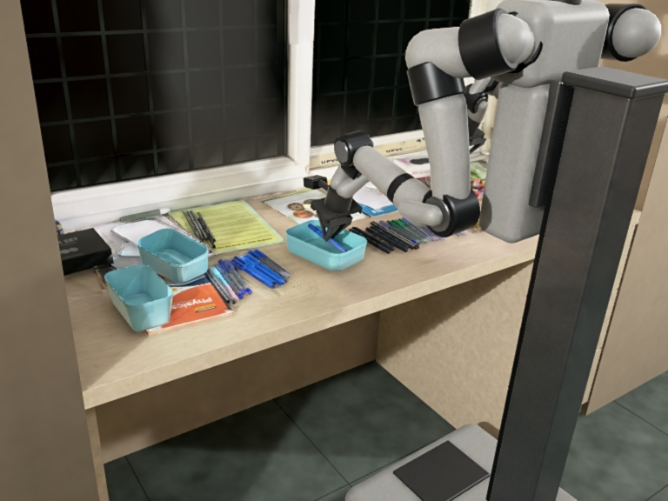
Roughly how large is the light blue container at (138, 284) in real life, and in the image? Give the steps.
Physical span: about 11.2 cm
Opposite edges: (114, 305), (169, 287)
Span in the image = sqrt((169 - 114)^2 + (305 - 287)^2) = 58 px
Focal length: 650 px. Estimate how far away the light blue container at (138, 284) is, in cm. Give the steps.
Depth = focal length * physical span / span in the image = 650 * 11.2 / 58 = 125.5 cm
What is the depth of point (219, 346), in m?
1.175
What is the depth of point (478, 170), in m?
2.042
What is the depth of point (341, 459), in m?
1.951
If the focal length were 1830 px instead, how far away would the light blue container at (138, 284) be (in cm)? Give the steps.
Depth = focal length * physical span / span in the image = 1830 * 11.2 / 58 = 353.4 cm
